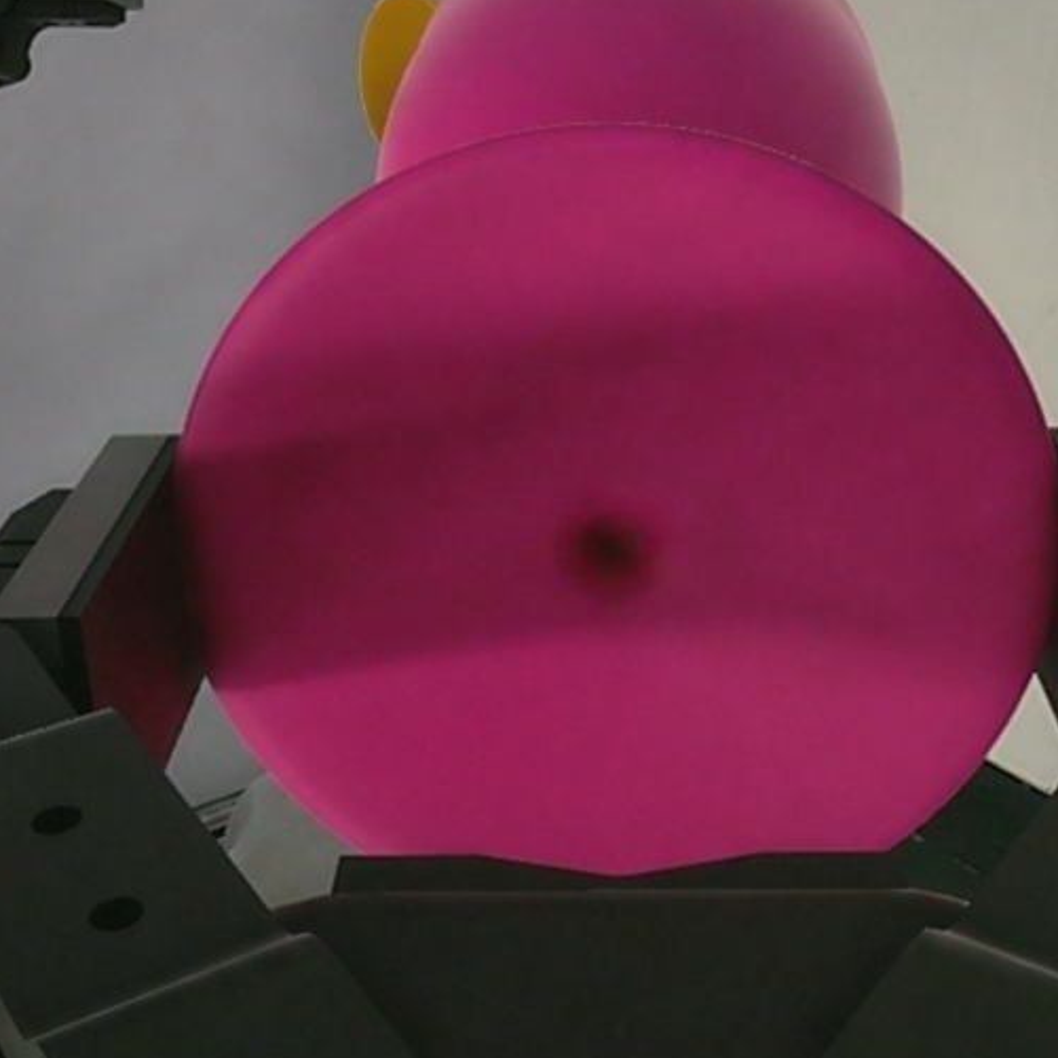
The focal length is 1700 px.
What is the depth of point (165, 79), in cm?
106.4
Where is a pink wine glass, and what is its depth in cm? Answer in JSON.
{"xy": [476, 537], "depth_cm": 14.7}
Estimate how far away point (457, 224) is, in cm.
13.2
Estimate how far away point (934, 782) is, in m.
0.152
